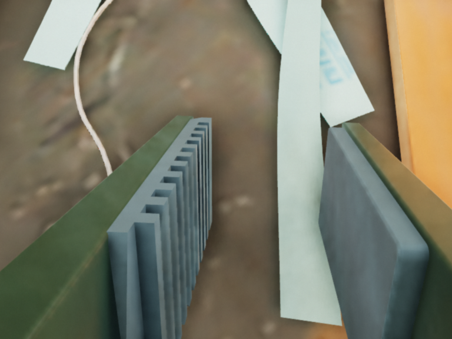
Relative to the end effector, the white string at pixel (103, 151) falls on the left.
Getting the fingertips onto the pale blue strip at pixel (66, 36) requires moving 0.056 m to the left, 0.027 m up and 0.037 m forward.
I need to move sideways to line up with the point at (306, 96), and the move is 0.011 m to the right.
